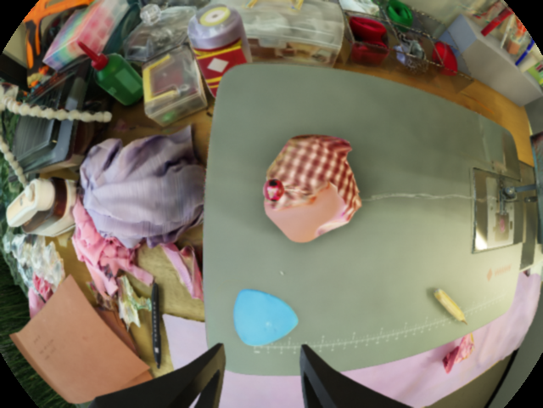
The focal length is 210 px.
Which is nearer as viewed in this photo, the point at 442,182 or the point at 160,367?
the point at 442,182

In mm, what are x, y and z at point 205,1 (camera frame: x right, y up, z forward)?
(-98, 300, 203)

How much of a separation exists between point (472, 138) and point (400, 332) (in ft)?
0.69

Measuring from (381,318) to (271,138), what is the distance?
0.16m

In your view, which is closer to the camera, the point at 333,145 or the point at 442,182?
the point at 333,145

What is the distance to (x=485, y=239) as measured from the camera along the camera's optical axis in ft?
0.46

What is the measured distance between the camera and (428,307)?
0.14 meters

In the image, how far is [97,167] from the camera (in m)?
0.18

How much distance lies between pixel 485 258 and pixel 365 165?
183 millimetres

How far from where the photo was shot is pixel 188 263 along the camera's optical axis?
223 mm

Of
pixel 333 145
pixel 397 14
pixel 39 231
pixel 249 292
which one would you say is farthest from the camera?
pixel 397 14

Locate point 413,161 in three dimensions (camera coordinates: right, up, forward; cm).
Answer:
(11.7, 3.4, 14.6)

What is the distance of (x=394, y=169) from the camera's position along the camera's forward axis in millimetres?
145

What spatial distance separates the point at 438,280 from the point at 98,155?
0.37m

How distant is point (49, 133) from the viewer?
0.14m

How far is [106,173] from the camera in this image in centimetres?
17.7

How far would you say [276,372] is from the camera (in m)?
0.13
